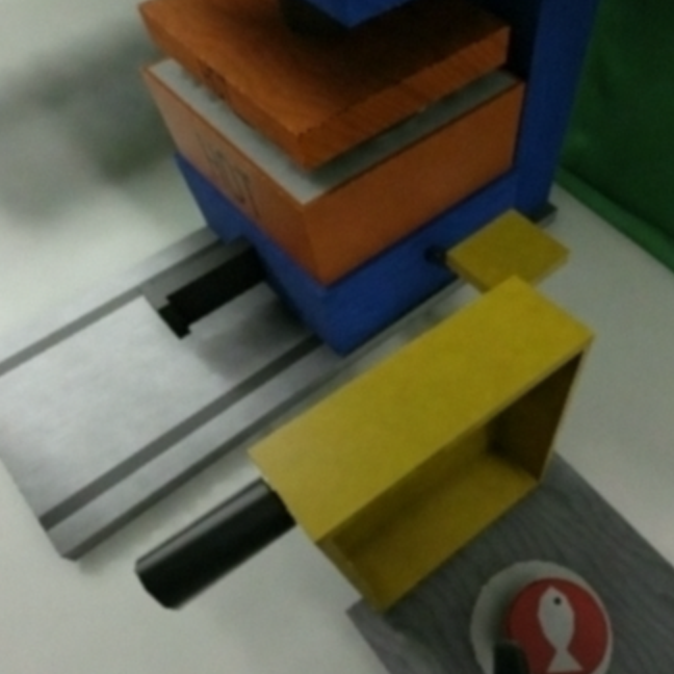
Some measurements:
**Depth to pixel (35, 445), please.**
28.1 centimetres.

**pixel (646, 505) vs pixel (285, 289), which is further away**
Pixel (285, 289).

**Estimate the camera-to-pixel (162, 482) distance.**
25.2 centimetres.

